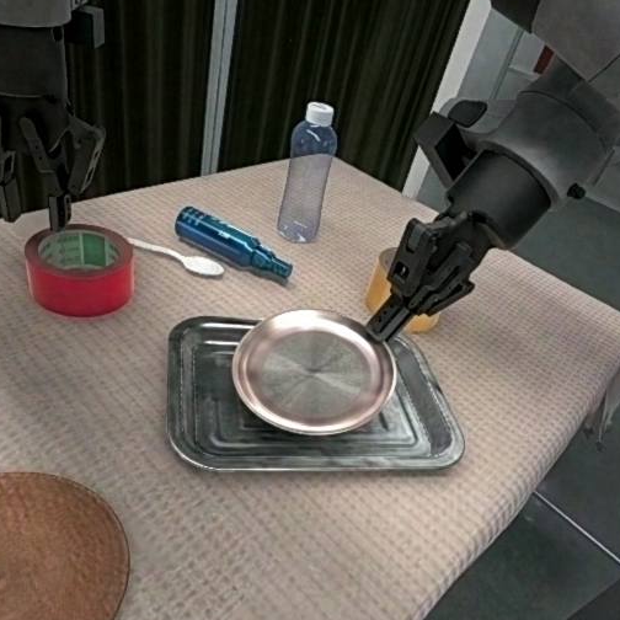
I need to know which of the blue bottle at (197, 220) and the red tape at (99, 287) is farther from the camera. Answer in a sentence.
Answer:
It would be the blue bottle.
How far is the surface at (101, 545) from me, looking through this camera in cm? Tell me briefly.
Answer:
About 33.1 centimetres from the camera.
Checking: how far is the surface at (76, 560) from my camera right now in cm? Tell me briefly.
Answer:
About 31.9 centimetres from the camera.
